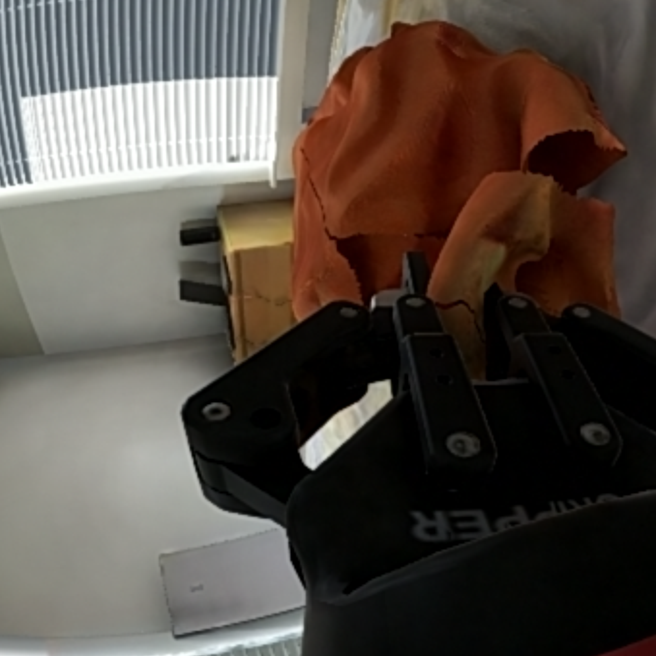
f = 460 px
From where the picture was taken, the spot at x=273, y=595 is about 1416mm away.
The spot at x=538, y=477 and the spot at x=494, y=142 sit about 208mm from each other.
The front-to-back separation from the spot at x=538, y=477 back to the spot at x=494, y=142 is 153mm.
